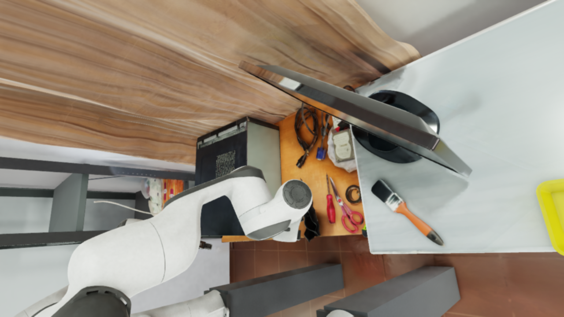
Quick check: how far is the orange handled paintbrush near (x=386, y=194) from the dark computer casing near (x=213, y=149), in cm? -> 75.3 cm.
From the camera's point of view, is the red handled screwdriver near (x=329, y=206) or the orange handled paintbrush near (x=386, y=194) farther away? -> The red handled screwdriver.
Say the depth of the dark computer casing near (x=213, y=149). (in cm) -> 120.3 cm.
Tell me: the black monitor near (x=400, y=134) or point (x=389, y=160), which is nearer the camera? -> The black monitor near (x=400, y=134).
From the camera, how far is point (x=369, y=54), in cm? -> 68.8 cm.
